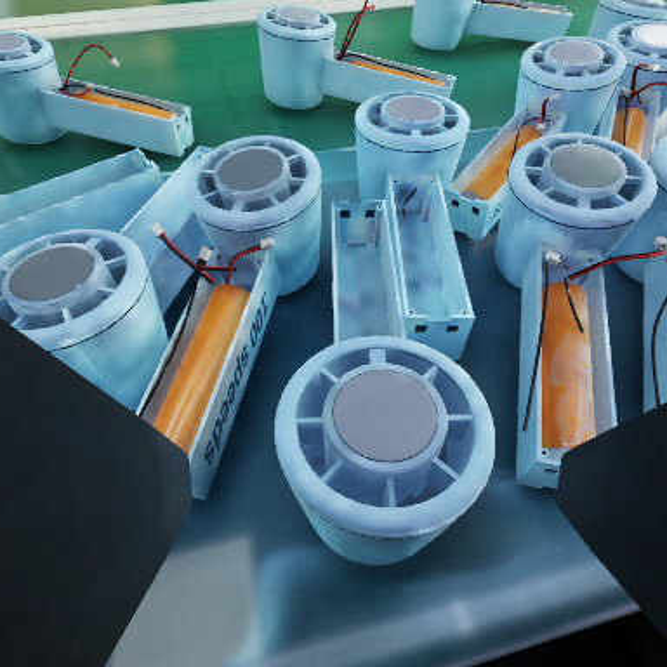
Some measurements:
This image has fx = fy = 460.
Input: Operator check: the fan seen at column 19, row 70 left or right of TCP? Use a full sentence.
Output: Horizontally, the fan seen at column 19, row 70 is offset from the gripper to the left.
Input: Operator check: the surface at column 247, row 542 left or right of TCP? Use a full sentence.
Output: Horizontally, the surface at column 247, row 542 is offset from the gripper to the left.
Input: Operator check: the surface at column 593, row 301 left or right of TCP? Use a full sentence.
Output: Horizontally, the surface at column 593, row 301 is offset from the gripper to the right.
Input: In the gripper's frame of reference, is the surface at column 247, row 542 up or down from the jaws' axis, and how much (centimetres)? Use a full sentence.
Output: For the arm to point straight at the surface at column 247, row 542, its up/down shift in the gripper's frame is 6 cm down.
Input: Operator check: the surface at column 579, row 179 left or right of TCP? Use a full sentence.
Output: Horizontally, the surface at column 579, row 179 is offset from the gripper to the right.
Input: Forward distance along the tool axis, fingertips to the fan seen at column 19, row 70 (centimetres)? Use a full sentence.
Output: To be level with the fan seen at column 19, row 70, the gripper must still advance 25 cm.
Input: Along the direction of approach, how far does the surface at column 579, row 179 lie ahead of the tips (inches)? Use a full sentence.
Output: Along the tool axis, the surface at column 579, row 179 sits beyond the tool tip by 5 in.
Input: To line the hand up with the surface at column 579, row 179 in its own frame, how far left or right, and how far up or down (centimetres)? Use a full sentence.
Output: To center the surface at column 579, row 179 on the tool axis, the gripper moves 9 cm to the right and 7 cm up.
